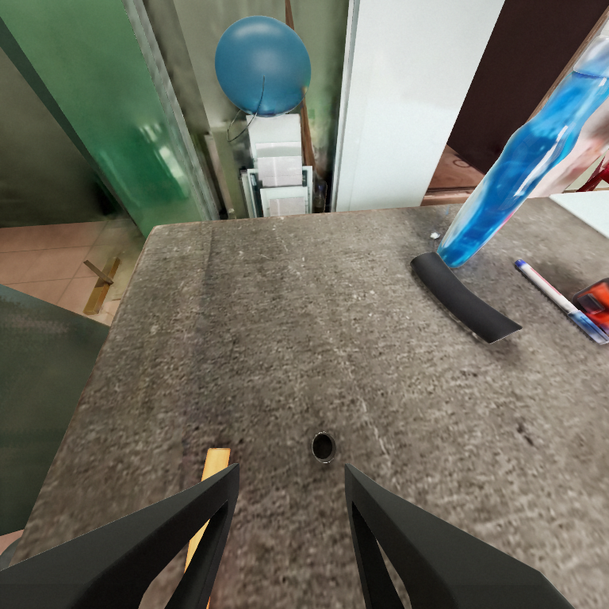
Prompt: How far ahead, along the approach direction, is the white marker pen located at (541,281) from the gripper fingers? In cm, please. No need to be exact.
Response: 17 cm.

Prompt: To point the jaws dead-on at the blue spray bottle located at (515,185), how much should they move horizontally and vertically in the gripper frame? In cm, please. No need to be exact.
Response: 22 cm right, 21 cm up.

Prompt: gripper has to go right for the white marker pen located at (541,281)? Return a boolean.
Response: True

Prompt: In the approach direction, what's the distance between the fingertips and the blue spray bottle located at (515,185)? In cm, please. No need to be exact.
Response: 9 cm.

Prompt: How much does the wrist need to advance for the fingertips to be even with the black tube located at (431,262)? In cm, please. No need to be exact.
Response: 16 cm.

Prompt: Along the approach axis only, how far from the fingertips to the spot at (208,226)? In cm, please. No need to be exact.
Response: 23 cm.

